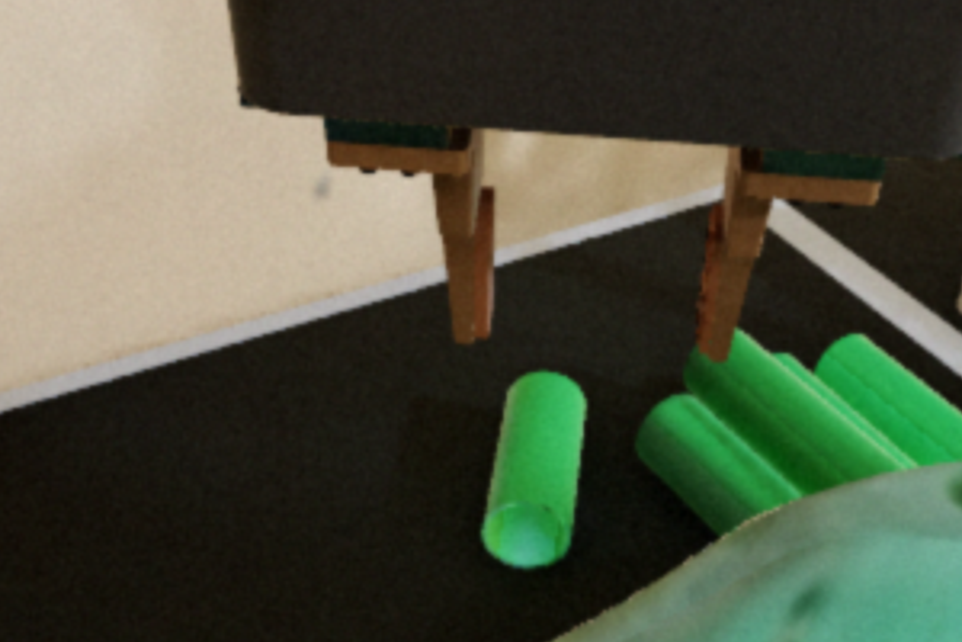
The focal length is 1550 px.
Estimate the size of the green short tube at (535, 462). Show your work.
Physical size ≈ 7.5 cm
Edges: (521, 567), (549, 372)
Size in the image = √((549 - 521)² + (567 - 372)²) = 197 px
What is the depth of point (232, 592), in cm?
51.8
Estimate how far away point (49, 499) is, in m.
0.55
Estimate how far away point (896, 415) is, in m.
0.59
